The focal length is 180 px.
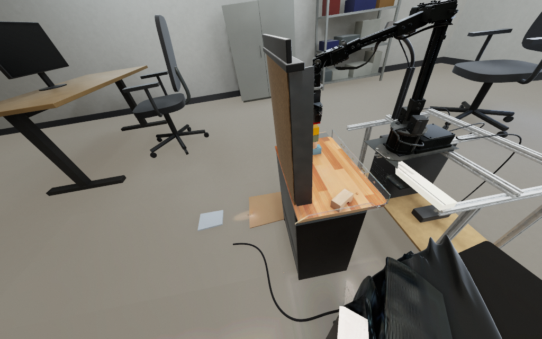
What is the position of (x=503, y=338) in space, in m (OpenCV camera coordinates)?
(0.403, 0.294, 0.314)

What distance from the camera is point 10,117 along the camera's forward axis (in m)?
1.207

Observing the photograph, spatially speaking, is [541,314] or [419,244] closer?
[541,314]

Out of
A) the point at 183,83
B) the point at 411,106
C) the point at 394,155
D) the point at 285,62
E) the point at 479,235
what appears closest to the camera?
the point at 285,62

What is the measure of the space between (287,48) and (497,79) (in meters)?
1.996

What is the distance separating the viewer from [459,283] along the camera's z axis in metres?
0.350

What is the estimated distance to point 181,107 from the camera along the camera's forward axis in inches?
68.37

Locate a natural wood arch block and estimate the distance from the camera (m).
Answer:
(343, 195), 0.501 m

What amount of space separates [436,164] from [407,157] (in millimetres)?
384

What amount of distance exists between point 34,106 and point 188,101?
1.014m

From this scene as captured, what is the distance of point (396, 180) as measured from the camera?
59.3 cm

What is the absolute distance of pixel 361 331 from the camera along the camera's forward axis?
0.339 metres

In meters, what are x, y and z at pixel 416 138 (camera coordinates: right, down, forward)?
(0.462, -0.098, 0.575)

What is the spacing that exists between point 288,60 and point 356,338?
0.507 meters

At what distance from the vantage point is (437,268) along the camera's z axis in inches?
15.02

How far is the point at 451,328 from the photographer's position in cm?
30.9

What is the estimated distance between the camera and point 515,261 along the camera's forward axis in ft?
1.312

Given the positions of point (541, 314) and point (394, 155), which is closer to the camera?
point (541, 314)
